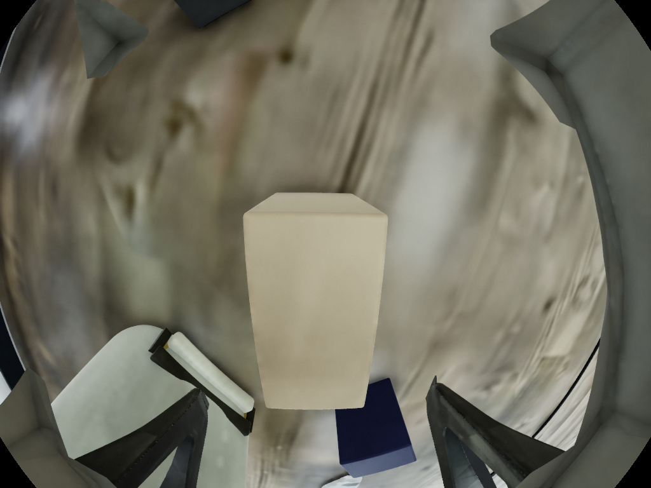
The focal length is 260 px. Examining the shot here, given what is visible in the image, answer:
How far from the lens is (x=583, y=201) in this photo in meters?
0.19

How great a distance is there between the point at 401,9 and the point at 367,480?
62.2 cm

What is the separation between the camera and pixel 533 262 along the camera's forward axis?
21.1 centimetres

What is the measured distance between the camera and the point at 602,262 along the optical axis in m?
0.22

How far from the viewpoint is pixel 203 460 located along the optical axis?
0.13 metres

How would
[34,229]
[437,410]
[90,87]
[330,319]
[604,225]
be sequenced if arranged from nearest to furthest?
[604,225] → [437,410] → [330,319] → [90,87] → [34,229]

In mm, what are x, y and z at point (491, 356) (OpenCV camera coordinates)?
(194, 131, 241)

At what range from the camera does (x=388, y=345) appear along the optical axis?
226 mm

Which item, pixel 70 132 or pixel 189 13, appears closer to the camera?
pixel 189 13

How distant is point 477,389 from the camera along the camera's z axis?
0.26 m

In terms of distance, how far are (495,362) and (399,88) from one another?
0.31 m

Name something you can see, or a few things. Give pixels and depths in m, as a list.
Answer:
- black power cable (585,366): 0.279 m
- tan box (344,239): 0.101 m
- navy box (364,435): 0.180 m

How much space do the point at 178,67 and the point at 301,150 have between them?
12.7 cm

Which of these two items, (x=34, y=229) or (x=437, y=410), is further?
(x=34, y=229)

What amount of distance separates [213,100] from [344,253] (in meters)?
0.16

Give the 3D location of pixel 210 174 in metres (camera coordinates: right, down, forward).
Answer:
(-0.086, -0.052, 0.178)

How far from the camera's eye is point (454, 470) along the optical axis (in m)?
0.06

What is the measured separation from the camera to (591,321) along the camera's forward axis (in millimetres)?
250
